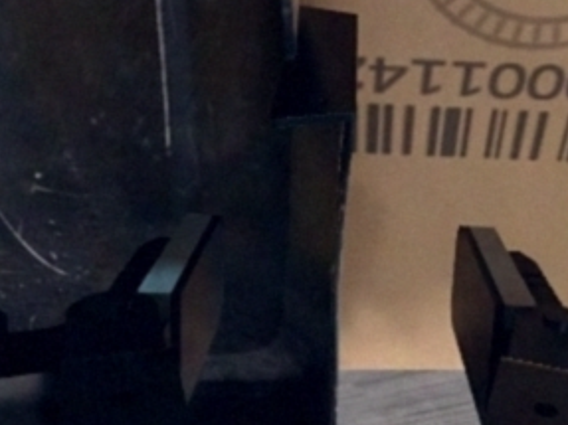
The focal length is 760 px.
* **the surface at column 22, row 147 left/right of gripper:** left
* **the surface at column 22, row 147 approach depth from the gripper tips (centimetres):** 5
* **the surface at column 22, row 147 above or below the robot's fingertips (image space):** above
